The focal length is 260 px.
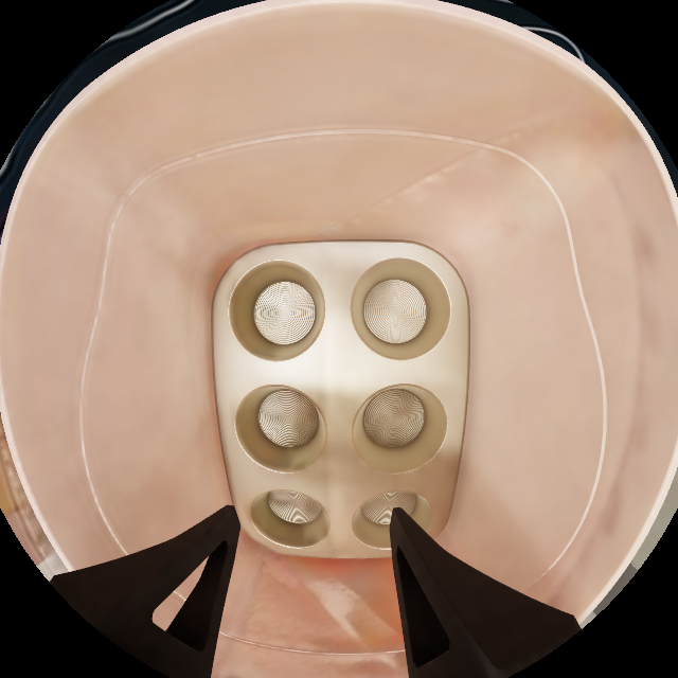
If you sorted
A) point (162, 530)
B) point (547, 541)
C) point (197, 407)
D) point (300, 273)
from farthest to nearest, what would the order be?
point (300, 273) > point (197, 407) > point (162, 530) > point (547, 541)

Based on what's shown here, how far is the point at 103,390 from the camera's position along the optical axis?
7.6cm

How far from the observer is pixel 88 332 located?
0.071m

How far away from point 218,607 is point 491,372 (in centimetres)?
17.8

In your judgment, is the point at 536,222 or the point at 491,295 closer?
the point at 536,222

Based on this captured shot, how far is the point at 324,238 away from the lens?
0.166 m

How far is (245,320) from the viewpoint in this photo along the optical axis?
182 millimetres

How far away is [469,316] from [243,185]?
6.14 inches

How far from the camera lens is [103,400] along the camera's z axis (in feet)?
0.247

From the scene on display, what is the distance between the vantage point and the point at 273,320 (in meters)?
0.193

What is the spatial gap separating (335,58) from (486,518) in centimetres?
22.8

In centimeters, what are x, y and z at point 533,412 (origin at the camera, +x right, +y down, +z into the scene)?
(9.3, 3.5, 9.7)

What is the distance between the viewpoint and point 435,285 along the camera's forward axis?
0.168 m

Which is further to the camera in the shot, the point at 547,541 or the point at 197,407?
the point at 197,407

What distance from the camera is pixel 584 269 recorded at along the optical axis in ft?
0.216

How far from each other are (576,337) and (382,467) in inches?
5.81

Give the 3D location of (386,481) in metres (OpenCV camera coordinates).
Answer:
(0.034, 0.102, 0.166)

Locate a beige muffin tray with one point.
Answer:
[381, 325]
